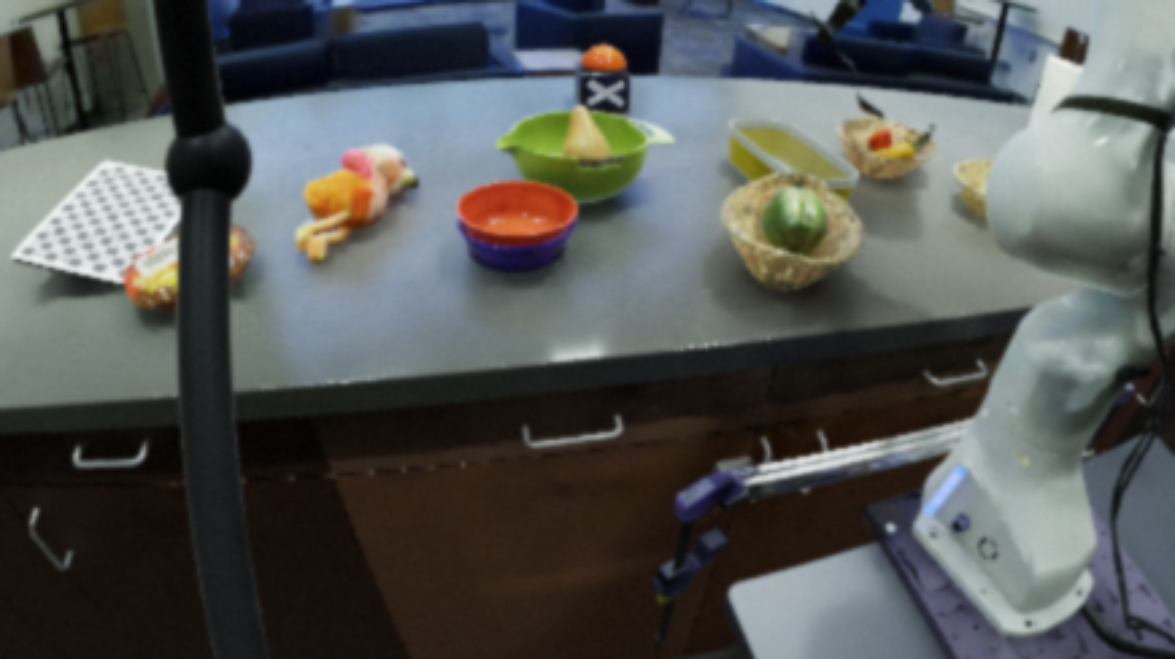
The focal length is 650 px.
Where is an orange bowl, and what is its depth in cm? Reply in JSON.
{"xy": [522, 222], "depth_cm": 79.1}
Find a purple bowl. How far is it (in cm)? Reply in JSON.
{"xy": [476, 249], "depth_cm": 70.6}
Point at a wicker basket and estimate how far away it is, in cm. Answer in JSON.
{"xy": [803, 271], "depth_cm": 68.4}
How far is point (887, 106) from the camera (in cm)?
142.6
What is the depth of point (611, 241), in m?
0.80
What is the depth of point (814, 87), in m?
1.49
